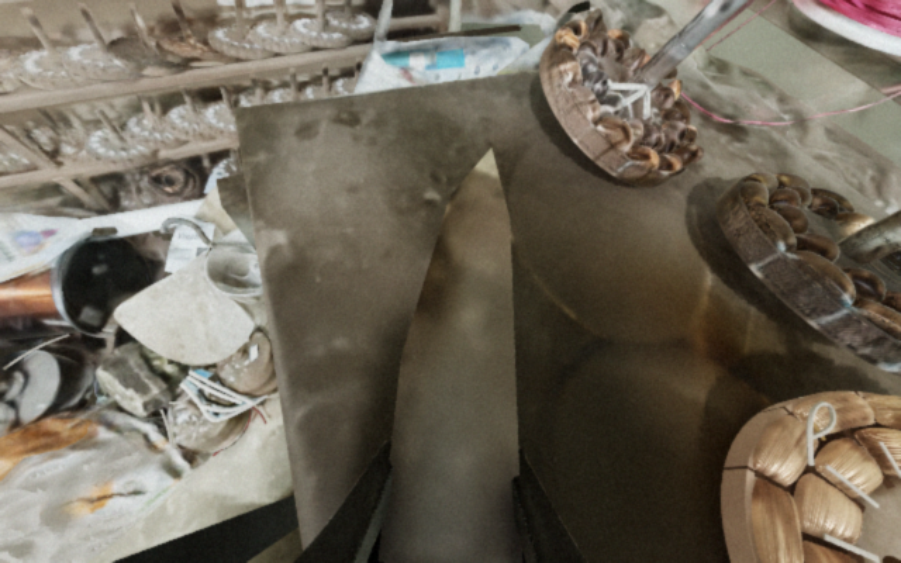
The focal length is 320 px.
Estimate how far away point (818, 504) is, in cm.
12.1
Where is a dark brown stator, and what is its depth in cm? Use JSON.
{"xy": [851, 283], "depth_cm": 15.0}
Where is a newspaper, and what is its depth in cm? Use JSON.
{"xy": [35, 241], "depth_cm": 60.1}
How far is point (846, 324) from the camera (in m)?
0.151
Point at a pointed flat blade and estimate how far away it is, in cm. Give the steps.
Location: (458, 341)
Opposite edges: (401, 355), (515, 355)
Size in the image = 515 − 401 = 114 px
Actual size ≈ 3.4 cm
Depth = focal length × actual size / size in the image = 320 × 3.4 / 114 = 9.5 cm
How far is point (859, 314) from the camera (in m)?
0.150
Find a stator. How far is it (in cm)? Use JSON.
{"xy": [580, 58], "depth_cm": 21.6}
